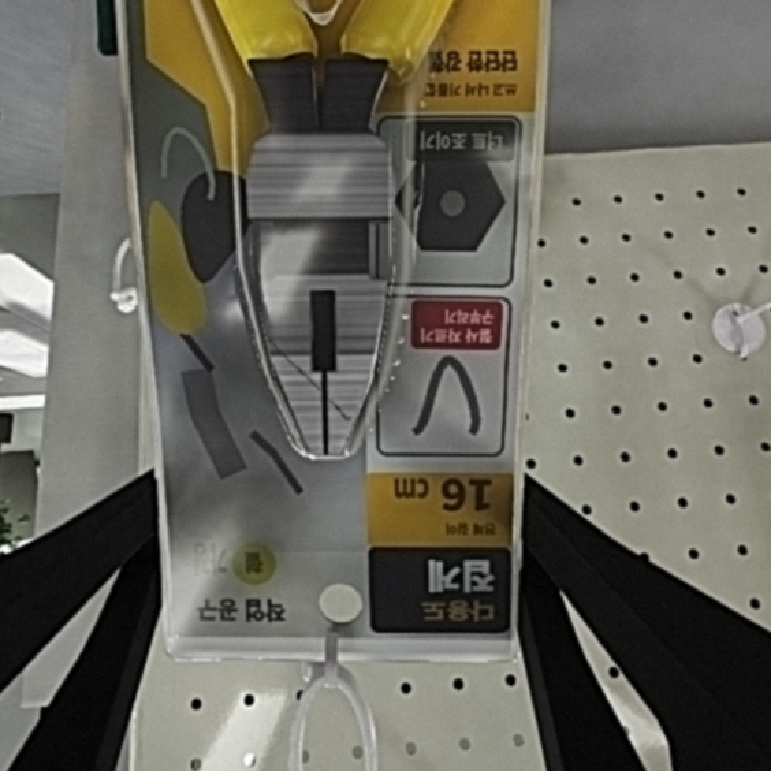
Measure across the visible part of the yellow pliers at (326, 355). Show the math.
Actual span ≈ 7.1 cm
Opposite edges: (143, 355), (530, 355)
Span in the image = 530 − 143 = 387 px
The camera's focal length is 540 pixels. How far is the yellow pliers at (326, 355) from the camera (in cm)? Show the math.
Distance from the camera = focal length × actual span / span in the image = 540 × 7.1 / 387 = 9.9 cm
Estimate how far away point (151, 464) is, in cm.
33.0
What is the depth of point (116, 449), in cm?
36.3
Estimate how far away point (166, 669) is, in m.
0.303
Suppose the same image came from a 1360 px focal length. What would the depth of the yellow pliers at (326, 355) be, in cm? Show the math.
Distance from the camera = focal length × actual span / span in the image = 1360 × 7.1 / 387 = 25.0 cm
